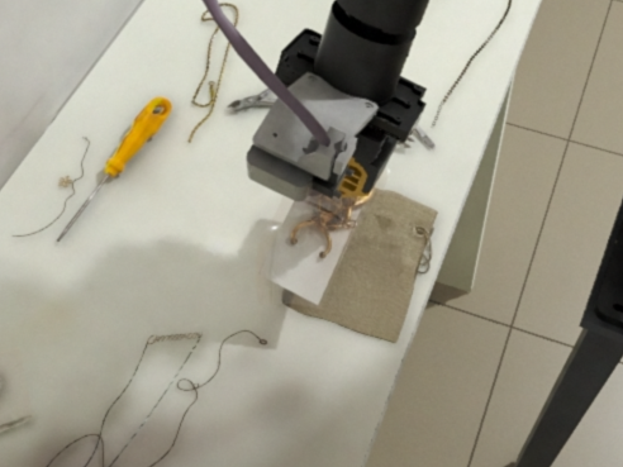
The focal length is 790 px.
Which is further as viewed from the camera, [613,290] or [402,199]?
[402,199]

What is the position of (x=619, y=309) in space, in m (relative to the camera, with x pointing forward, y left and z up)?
(0.574, -0.232, -0.057)

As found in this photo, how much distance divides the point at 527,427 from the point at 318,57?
961mm

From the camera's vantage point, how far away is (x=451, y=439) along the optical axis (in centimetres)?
129.3

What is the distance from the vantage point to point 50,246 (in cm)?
66.9

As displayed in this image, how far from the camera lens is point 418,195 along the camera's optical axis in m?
0.665

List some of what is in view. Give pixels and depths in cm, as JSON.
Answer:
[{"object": "yellow handled screwdriver", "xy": [148, 129], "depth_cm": 70.7}]

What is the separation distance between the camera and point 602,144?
157.7 centimetres

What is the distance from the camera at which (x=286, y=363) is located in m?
0.596

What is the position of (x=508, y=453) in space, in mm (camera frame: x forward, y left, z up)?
(1272, -324, -361)

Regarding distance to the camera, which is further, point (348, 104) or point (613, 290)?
point (613, 290)

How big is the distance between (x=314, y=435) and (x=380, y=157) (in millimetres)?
203

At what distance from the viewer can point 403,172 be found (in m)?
0.678

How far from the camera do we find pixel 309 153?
1.519 feet

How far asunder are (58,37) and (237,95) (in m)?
0.160

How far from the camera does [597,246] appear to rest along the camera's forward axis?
4.777 ft

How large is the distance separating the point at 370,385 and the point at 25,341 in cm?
26.5
